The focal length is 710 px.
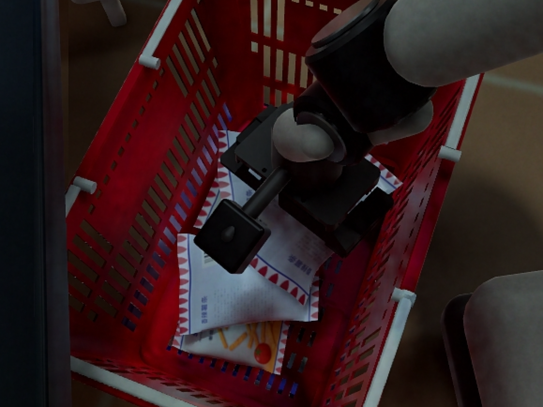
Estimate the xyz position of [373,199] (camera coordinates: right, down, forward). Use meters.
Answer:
(0.083, -0.003, 0.581)

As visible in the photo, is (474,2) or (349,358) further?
(349,358)

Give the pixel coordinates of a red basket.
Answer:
(417, 223)

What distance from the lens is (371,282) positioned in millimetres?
633

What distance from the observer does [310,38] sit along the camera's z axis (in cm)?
64.7

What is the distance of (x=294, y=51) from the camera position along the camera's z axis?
66.9cm

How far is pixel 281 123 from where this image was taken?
0.50 meters

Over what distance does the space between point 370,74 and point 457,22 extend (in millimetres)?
63

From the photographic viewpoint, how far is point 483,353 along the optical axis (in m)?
0.62

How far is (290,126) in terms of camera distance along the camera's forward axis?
0.48 meters

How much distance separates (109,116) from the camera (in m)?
0.55

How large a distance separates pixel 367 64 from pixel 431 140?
0.820ft

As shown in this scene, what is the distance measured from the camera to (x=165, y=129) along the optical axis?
0.62 metres

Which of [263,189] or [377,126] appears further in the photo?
[263,189]

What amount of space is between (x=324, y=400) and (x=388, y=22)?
38.0 cm

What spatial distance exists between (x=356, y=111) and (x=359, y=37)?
1.70 inches

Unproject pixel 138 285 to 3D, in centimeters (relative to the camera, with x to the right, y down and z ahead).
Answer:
(-12.1, 7.5, 65.2)
